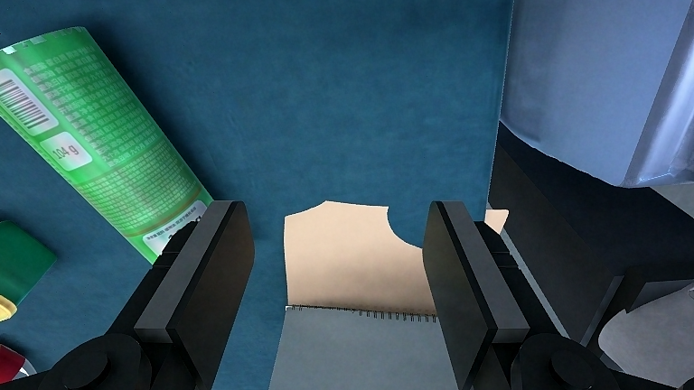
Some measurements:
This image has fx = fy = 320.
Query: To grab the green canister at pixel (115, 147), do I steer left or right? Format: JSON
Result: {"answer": "left"}
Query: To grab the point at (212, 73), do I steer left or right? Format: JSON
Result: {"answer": "left"}
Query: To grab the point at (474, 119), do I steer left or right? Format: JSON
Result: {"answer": "right"}
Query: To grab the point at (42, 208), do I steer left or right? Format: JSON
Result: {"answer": "left"}
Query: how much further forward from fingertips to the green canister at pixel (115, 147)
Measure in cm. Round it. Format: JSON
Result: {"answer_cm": 11}
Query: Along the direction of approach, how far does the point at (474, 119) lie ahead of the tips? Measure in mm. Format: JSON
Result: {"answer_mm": 165}
